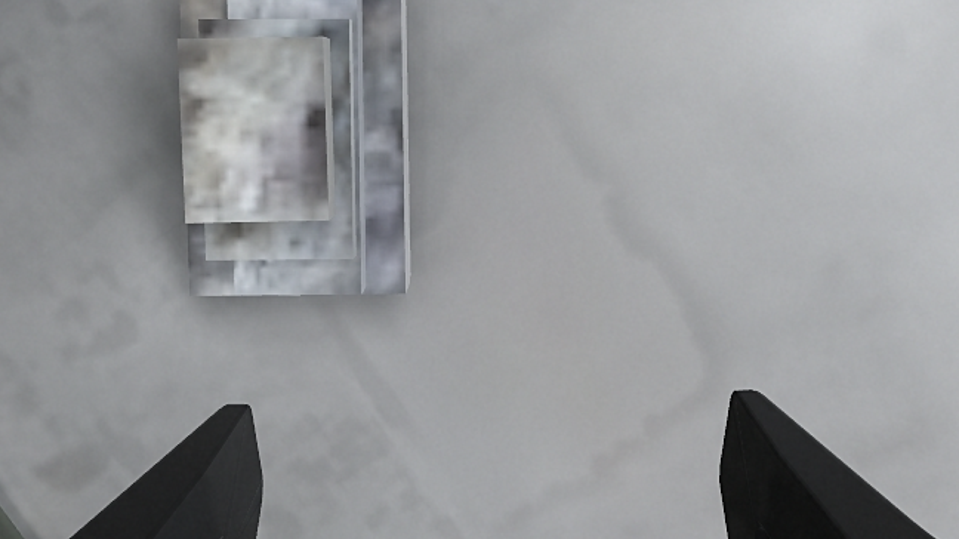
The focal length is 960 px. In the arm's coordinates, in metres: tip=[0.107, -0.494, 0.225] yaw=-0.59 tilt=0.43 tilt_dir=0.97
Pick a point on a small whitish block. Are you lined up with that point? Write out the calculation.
Small whitish block: at (281, 165)
Going straight down, the gripper lands at: (488, 249)
Gap right in the picture ≈ -0.042 m
Gap up in the picture ≈ 0.025 m
Picture right, in the arm's axes = (cos(yaw), sin(yaw)) = (cos(-0.59), sin(-0.59)) = (0.831, -0.556)
Picture up, in the arm's axes = (-sin(yaw), cos(yaw)) = (0.556, 0.831)
Move = gap right × picture right + gap up × picture up = -0.042 × (0.831, -0.556) + 0.025 × (0.556, 0.831) = (-0.021, 0.044) m
New position = tip + move = (0.107, -0.494) + (-0.021, 0.044) = (0.086, -0.450) m
Distance to move = √((-0.021)² + 0.044²) = 0.049 m
Lined up (within 0.02 m)? 0.049 ≥ 0.02, so no
